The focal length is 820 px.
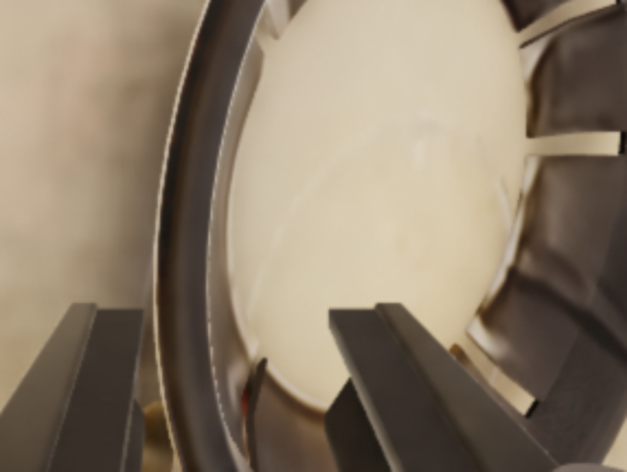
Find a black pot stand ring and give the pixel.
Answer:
(571,297)

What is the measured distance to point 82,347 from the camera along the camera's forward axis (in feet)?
0.37

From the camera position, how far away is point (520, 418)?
32.2cm

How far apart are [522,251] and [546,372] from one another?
0.05m

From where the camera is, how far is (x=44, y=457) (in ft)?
0.28

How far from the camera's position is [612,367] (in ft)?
1.09

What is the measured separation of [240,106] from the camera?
210 millimetres

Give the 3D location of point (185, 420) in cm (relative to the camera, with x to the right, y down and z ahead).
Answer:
(-2.6, 3.7, 16.7)

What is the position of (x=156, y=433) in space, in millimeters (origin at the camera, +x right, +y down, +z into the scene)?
(-35, 43, 179)

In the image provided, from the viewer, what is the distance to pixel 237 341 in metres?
0.23

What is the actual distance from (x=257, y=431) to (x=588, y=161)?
181 mm

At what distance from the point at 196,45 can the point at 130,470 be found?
77mm

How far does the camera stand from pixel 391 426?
0.10 m

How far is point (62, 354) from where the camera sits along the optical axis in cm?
11.0
